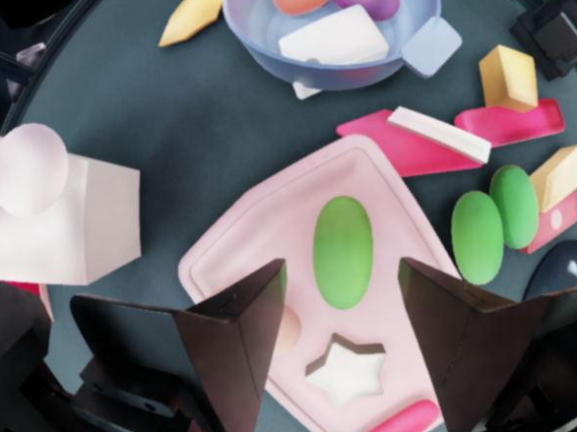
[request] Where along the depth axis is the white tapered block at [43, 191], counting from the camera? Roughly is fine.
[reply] 0.08 meters
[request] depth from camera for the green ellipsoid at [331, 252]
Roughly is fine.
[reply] 0.13 meters
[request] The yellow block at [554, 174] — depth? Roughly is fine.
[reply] 0.12 meters
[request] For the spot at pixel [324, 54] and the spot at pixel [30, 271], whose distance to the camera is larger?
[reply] the spot at pixel [324, 54]
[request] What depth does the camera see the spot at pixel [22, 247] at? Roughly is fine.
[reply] 0.08 meters
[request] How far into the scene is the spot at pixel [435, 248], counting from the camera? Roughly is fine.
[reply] 0.14 meters
